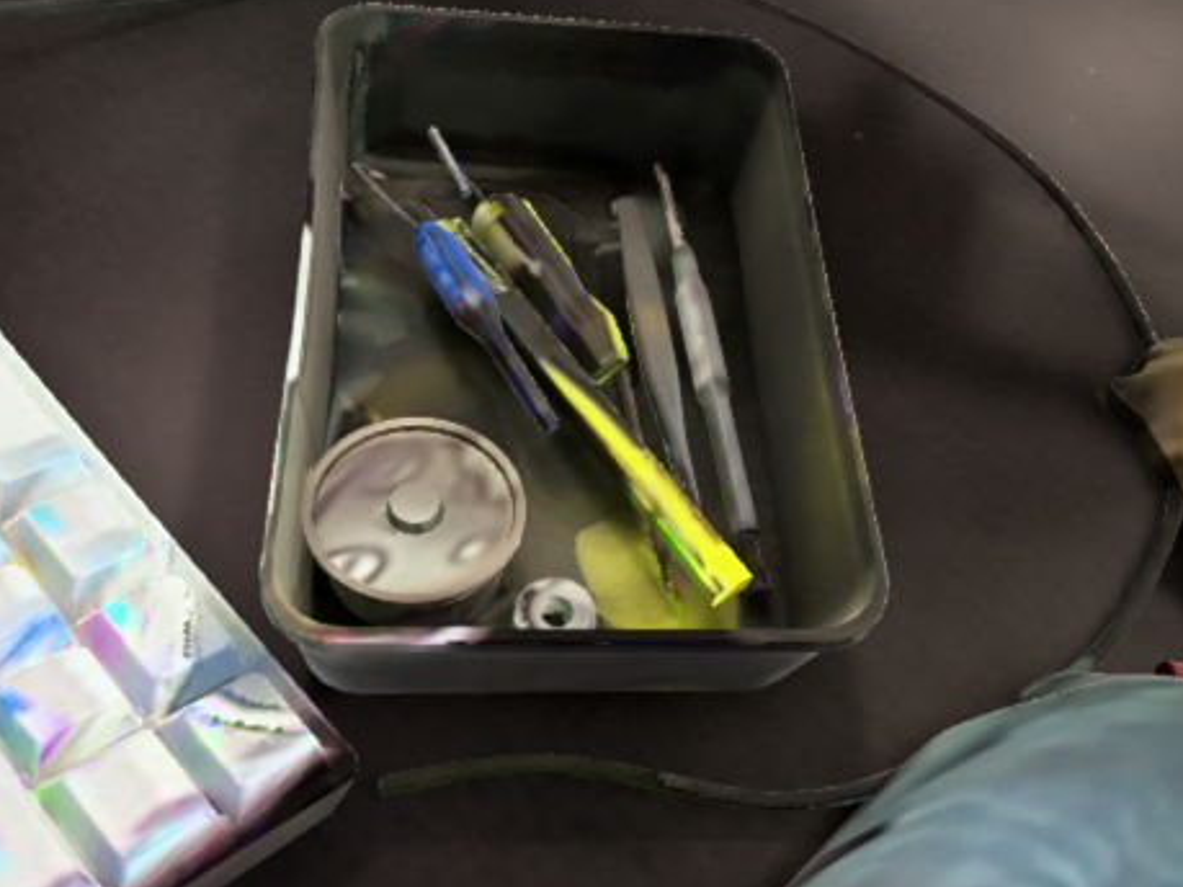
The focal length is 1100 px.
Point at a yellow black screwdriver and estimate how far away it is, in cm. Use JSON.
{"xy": [596, 331], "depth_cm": 24.4}
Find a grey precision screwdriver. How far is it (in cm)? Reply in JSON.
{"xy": [694, 336], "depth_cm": 26.0}
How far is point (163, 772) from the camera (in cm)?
17.4
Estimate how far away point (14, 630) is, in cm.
18.0
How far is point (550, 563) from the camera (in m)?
0.23
